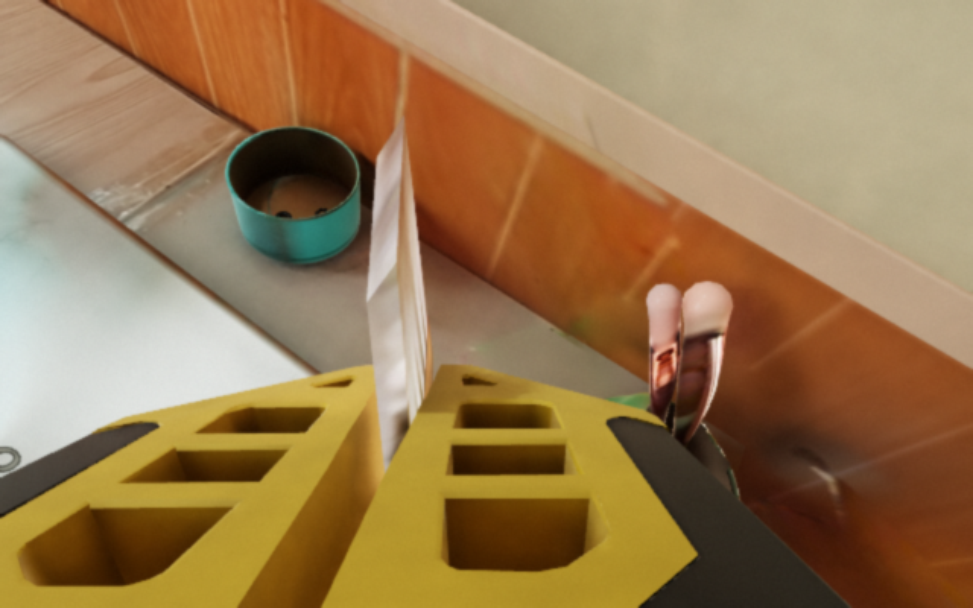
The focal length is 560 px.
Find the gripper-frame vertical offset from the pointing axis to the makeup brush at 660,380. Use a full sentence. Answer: The gripper's vertical error to the makeup brush at 660,380, expressed in its own frame, is 0.105 m down.
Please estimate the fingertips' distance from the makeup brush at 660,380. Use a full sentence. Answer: Measured from the fingertips, the makeup brush at 660,380 is 0.199 m away.
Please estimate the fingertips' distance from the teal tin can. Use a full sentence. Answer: Measured from the fingertips, the teal tin can is 0.342 m away.
